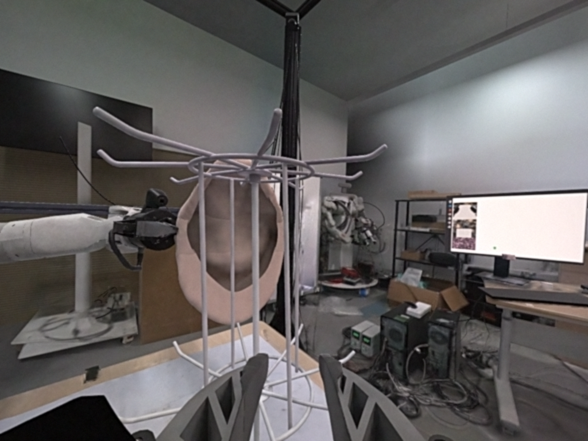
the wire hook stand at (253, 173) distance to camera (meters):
0.191
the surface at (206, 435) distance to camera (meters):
0.080
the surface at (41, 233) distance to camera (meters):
0.446
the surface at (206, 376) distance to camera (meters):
0.172
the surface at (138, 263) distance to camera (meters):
0.477
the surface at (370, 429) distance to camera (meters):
0.072
